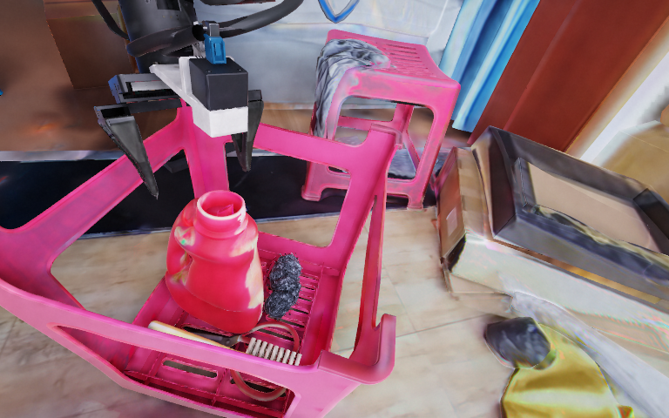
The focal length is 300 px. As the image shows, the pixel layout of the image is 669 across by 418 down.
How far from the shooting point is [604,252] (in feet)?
1.71

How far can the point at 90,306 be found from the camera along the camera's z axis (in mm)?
474

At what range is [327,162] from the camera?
465 mm

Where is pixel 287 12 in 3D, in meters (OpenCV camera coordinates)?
(-0.035, -0.145, 0.225)

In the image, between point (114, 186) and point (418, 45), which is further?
point (418, 45)

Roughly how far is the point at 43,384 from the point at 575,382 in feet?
2.51

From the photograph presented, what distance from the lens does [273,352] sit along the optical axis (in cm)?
41.1

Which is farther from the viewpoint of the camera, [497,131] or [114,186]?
[497,131]

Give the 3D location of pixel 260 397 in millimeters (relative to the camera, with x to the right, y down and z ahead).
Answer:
(-98, 247, 399)

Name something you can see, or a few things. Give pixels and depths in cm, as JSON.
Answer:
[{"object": "grey rag", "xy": [341, 58], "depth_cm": 55.5}, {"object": "red detergent jug", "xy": [213, 227], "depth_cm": 33.8}]

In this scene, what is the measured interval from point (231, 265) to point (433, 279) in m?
0.43

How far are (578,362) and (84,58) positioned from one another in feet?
4.69

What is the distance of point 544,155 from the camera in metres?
0.74

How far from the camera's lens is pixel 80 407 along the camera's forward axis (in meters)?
0.38

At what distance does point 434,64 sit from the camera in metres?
0.70

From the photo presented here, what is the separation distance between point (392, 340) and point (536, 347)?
1.430 ft

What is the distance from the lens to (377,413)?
0.43 metres

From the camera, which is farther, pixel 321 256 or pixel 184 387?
pixel 321 256
